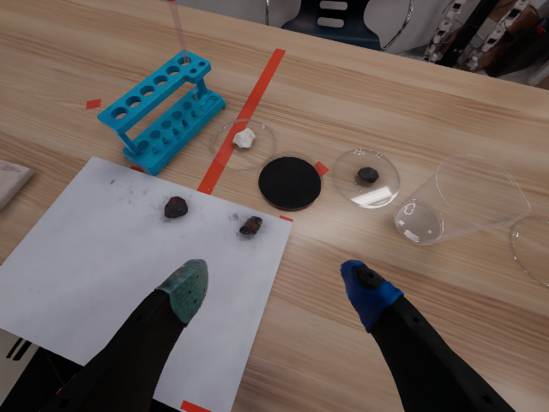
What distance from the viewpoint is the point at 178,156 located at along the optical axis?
0.321 m

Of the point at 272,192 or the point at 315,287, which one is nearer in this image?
the point at 315,287

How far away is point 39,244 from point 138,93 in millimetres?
214

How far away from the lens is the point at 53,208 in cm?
28.3

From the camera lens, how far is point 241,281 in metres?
0.253

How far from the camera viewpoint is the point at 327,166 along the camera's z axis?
0.320m

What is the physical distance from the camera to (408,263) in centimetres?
26.8

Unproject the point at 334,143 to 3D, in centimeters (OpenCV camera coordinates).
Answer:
(9.0, -9.4, 33.7)

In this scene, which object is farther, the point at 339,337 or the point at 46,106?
the point at 46,106

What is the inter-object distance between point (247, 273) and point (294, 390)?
0.392 feet

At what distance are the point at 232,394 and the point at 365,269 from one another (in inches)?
7.93

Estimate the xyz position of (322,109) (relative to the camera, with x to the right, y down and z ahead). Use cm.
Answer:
(7.8, -15.8, 36.5)

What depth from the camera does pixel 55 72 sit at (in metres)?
0.384

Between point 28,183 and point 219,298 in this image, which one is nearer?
point 219,298

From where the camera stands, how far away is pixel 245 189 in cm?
30.2

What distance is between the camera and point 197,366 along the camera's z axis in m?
0.221

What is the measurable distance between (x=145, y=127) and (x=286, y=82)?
24.3 centimetres
